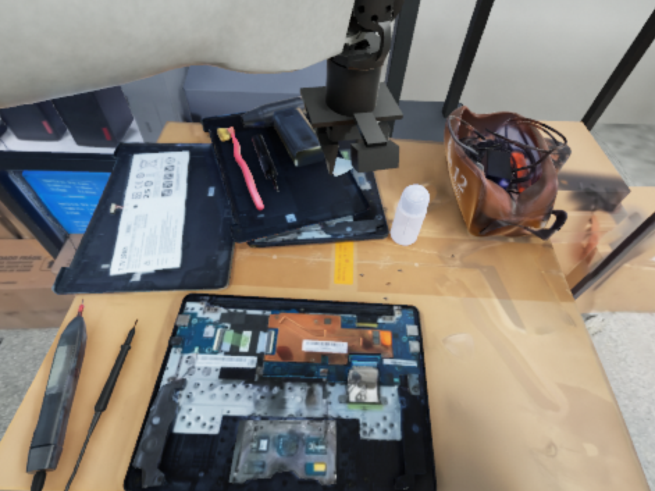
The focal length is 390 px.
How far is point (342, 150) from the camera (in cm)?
67.5
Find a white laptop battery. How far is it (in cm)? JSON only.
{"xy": [156, 227], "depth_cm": 53.8}
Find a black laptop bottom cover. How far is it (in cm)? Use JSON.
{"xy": [216, 244], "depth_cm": 53.8}
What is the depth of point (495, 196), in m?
0.525
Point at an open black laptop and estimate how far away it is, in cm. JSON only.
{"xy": [282, 372], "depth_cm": 42.9}
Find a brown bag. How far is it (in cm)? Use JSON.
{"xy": [484, 205], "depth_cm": 53.1}
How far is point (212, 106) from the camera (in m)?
0.817
